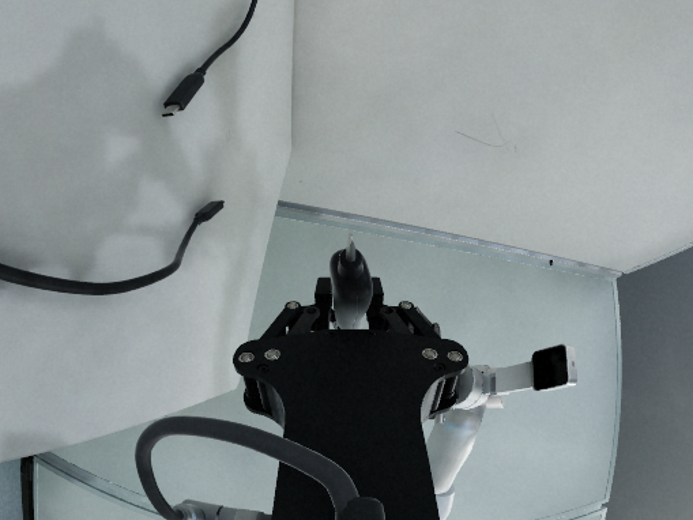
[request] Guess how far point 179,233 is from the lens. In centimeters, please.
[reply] 20.8 cm.
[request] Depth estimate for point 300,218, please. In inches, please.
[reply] 39.2 in.
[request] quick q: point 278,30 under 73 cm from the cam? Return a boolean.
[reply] True
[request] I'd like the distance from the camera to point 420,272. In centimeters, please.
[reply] 100.0 cm.
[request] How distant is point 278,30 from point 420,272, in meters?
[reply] 0.799 m.
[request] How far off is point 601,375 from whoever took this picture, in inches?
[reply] 38.3 in.
